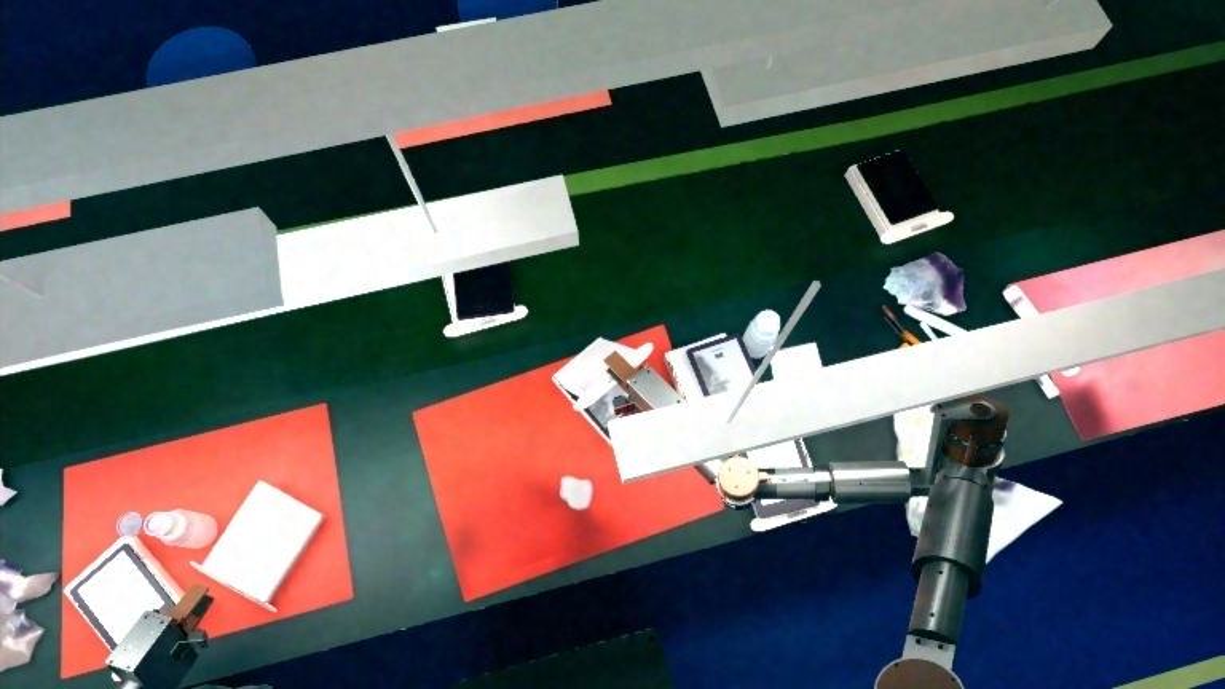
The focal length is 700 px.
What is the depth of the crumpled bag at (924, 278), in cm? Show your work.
Actual size ≈ 14.7 cm
Opposite edges: (891, 270), (963, 289)
Size in pixels = √((963 - 891)² + (289 - 270)²) = 74 px
Depth = focal length · actual size / size in pixels = 700 · 14.7 / 74 = 139.1 cm
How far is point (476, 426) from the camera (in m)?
1.355
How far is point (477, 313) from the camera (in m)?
1.391
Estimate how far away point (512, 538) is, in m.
1.284
